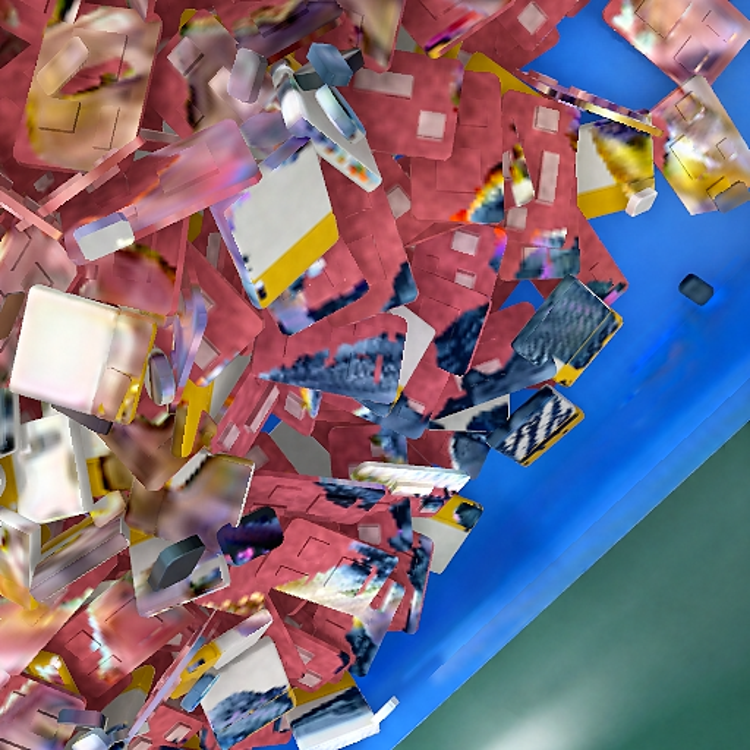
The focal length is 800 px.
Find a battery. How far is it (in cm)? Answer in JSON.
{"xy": [68, 375], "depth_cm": 13.1}
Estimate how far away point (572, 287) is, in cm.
15.7
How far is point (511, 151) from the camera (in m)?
0.145
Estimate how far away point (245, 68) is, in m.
0.116
